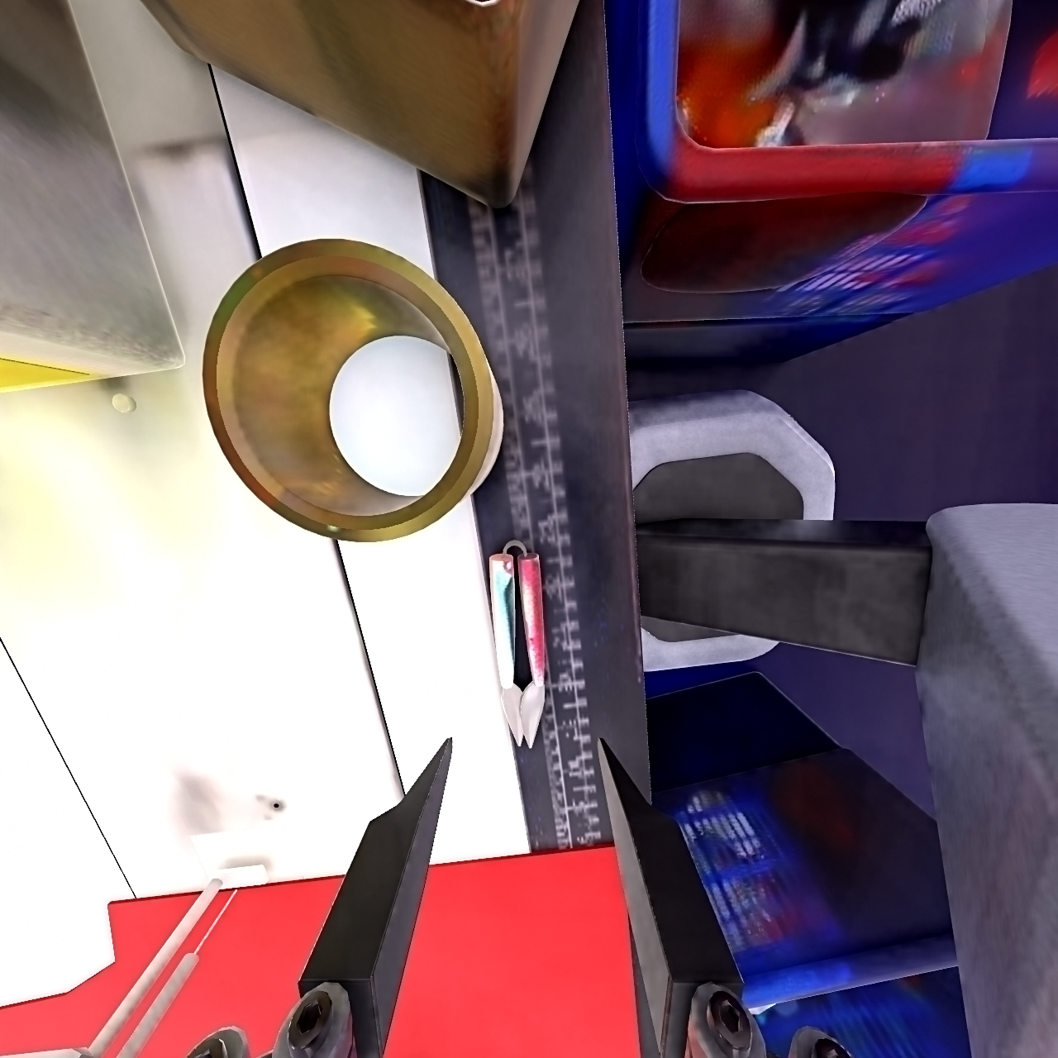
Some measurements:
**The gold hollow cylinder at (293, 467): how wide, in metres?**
0.08m.

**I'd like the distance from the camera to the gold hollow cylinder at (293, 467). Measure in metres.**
0.11m.

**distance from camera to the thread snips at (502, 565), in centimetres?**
14cm.

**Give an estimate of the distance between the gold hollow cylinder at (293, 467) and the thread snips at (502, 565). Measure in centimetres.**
8cm.

